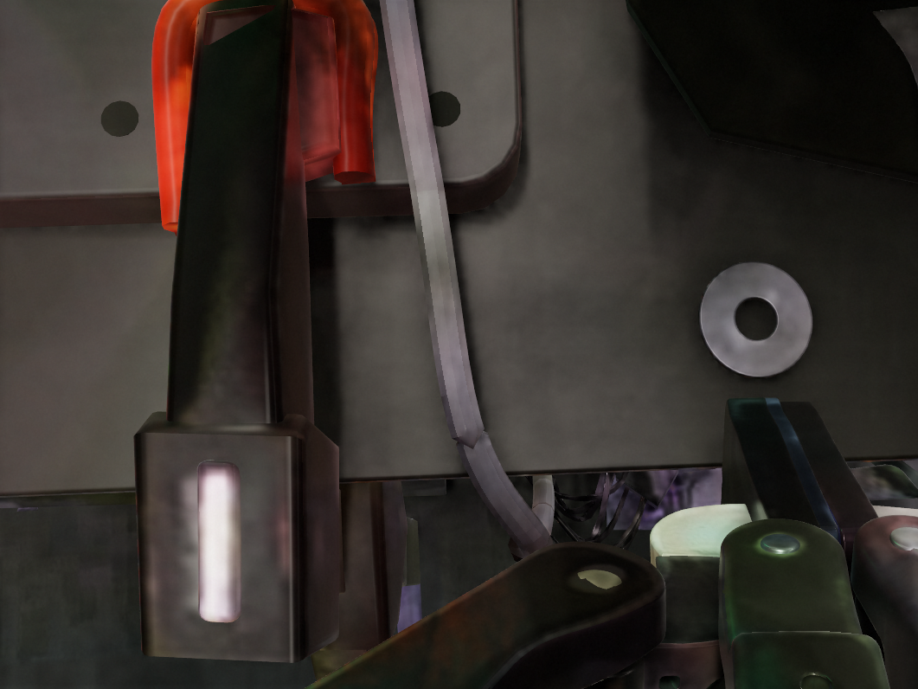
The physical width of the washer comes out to 19 mm.
